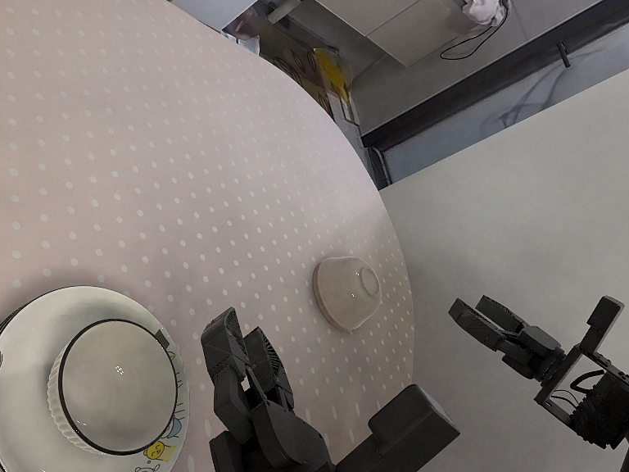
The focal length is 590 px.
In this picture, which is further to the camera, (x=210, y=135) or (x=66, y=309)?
(x=210, y=135)

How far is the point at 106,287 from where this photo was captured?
646 millimetres

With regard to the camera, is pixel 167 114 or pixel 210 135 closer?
pixel 167 114

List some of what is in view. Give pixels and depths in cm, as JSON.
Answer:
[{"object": "pinkish-grey bowl", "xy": [352, 288], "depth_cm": 92.2}, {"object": "white ribbed bowl", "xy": [125, 369], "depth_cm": 57.4}]

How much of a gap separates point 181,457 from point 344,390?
333mm

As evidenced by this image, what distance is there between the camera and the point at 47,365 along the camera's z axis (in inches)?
21.02

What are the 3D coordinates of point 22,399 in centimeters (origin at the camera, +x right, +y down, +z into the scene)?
(-25.3, 14.2, 50.5)

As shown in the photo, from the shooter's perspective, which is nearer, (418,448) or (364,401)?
(418,448)

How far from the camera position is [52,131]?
668 mm

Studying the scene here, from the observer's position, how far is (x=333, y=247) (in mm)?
1044

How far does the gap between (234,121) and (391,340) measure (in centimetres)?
48.0

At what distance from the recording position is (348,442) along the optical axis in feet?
2.852

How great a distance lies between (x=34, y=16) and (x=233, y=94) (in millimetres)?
340

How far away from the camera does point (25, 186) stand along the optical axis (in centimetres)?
61.5

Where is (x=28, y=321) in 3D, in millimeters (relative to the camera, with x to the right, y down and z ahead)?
(-256, 77, 523)

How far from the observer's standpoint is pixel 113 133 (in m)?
0.740

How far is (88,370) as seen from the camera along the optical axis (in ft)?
1.813

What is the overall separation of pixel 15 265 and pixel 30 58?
0.263 m
